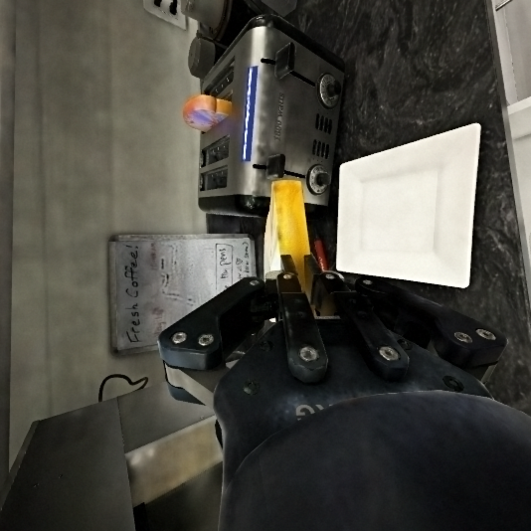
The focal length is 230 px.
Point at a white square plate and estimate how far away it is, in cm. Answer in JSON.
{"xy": [387, 195], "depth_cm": 34.3}
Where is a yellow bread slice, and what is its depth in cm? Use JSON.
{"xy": [285, 220], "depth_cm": 16.7}
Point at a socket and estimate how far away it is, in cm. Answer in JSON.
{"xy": [164, 13], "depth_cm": 68.1}
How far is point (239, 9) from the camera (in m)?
0.539
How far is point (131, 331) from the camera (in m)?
0.548
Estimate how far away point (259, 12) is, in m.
0.576
